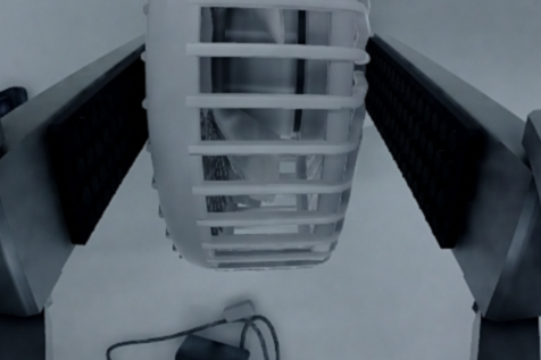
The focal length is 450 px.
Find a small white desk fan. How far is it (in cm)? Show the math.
Pixel: (271, 56)
Endpoints: (145, 61), (369, 55)
Span in the image = sqrt((369 - 145)^2 + (61 - 55)^2) = 224 px
True span ≈ 4.1 cm
Depth = focal length * true span / span in the image = 450 * 4.1 / 224 = 8.2 cm
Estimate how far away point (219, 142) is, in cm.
8.5
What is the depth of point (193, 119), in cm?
8.2
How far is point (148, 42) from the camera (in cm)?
7.9
